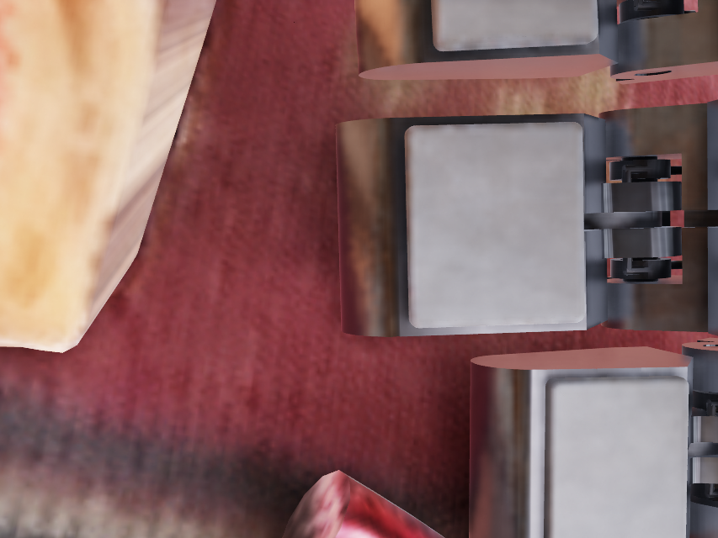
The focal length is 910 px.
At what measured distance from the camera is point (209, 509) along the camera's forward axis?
126mm

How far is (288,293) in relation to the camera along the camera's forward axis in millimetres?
139

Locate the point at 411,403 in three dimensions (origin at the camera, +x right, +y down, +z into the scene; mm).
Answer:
(8, 22, 147)

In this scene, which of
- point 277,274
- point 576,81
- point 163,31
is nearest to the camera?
point 163,31

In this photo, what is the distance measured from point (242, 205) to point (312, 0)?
0.039 metres

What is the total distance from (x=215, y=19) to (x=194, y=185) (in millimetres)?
27

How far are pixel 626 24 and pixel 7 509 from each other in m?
0.102

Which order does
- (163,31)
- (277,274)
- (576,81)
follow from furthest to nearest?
(576,81)
(277,274)
(163,31)

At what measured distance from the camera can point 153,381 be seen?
0.125m

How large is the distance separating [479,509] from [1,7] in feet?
0.308

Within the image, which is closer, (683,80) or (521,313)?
(521,313)

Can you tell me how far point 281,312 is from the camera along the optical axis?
5.42 inches

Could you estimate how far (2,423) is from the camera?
4.50 inches

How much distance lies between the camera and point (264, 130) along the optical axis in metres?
0.142

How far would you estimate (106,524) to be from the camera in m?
0.119

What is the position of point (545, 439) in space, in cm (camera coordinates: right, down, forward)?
(2.7, 2.4, 13.1)

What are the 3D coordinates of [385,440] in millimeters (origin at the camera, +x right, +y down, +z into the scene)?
(4, 27, 143)

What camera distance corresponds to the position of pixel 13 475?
4.48 inches

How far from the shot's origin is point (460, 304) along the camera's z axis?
0.117m

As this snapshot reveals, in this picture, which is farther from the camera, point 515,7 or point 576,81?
point 576,81

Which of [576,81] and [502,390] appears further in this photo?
[576,81]

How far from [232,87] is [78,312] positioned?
0.188ft
